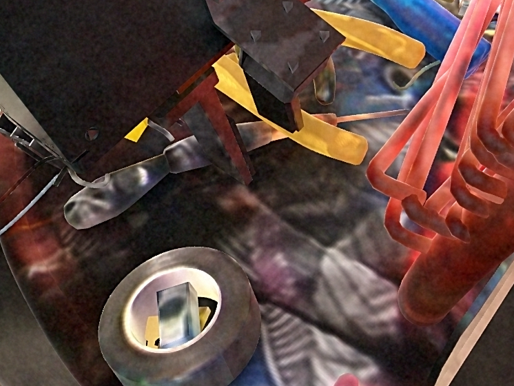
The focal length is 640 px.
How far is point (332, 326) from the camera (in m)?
0.270
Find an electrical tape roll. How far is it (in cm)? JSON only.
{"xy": [218, 353], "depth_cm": 23.3}
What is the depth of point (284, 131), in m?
0.321
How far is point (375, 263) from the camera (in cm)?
30.4
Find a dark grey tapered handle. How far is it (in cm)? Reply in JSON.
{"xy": [82, 209], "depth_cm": 29.9}
